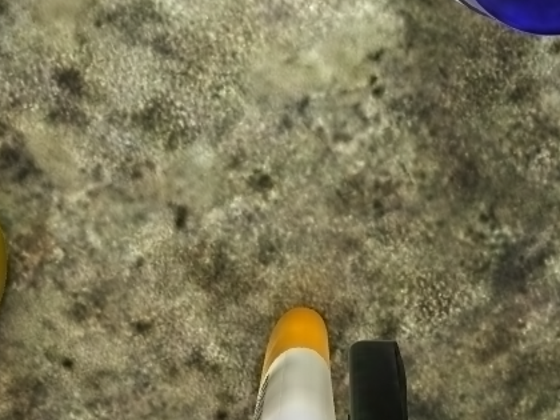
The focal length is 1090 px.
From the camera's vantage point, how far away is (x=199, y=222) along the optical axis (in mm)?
325

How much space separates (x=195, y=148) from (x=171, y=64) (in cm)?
2.5

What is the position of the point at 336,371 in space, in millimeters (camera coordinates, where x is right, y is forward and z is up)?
(18, 337, -50)

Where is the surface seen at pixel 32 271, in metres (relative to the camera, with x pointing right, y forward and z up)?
(-0.073, 0.331, -0.018)

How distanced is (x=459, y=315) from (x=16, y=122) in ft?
0.468

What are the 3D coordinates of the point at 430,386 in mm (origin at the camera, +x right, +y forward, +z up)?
(47, 337, -55)

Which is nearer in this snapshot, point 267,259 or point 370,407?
point 370,407

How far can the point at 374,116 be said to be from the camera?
1.032 feet

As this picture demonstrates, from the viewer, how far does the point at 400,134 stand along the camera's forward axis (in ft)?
1.036

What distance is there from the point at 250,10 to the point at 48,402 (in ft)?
0.446

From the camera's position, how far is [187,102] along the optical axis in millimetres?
315

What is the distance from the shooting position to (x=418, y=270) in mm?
327

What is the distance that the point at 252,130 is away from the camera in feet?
1.040

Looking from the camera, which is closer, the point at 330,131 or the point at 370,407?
the point at 370,407

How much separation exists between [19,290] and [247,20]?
10.6 centimetres

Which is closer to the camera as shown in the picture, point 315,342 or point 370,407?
point 370,407

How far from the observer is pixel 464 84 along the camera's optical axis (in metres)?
0.311

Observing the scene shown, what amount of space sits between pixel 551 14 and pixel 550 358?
170 millimetres

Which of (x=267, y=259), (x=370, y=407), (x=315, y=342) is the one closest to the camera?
(x=370, y=407)

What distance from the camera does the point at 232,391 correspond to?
13.38 inches

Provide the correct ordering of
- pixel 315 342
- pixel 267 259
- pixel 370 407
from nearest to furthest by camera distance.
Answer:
pixel 370 407
pixel 315 342
pixel 267 259

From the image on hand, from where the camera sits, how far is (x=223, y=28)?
1.015ft
